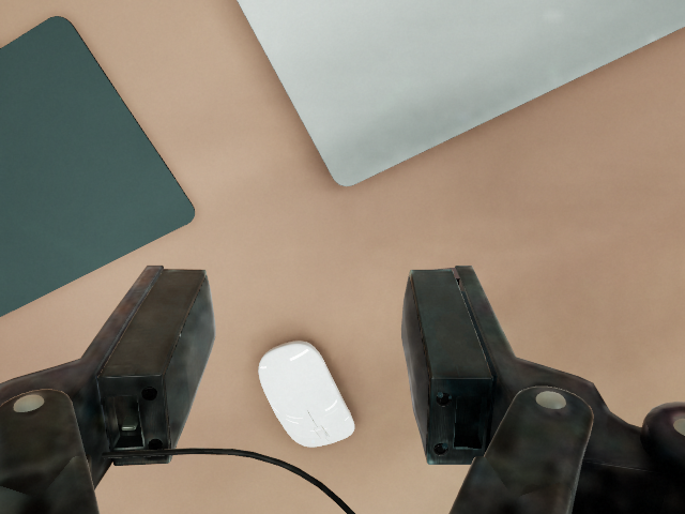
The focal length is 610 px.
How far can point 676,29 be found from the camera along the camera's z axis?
396 mm

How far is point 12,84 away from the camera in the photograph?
0.42 meters

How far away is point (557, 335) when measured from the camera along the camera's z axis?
1.692 ft

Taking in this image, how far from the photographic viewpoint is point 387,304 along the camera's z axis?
1.647 feet

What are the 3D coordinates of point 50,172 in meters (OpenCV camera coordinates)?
(-0.214, -0.062, 0.449)

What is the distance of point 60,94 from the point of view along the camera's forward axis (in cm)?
42.5

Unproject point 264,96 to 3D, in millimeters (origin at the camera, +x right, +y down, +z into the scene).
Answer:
(-54, -112, 428)

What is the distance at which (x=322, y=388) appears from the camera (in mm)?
508

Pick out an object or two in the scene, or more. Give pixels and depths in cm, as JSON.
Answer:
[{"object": "white mouse", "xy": [290, 367], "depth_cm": 50.3}]

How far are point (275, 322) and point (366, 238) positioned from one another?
107 mm

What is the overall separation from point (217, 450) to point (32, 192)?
42.1 cm

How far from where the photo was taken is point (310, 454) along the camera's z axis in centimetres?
57.4

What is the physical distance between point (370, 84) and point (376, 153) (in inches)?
1.90

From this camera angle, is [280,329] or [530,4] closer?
[530,4]

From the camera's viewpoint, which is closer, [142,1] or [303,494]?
[142,1]

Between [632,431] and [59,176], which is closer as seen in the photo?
[632,431]

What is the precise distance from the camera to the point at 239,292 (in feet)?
1.63

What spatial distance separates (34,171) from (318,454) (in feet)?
1.12
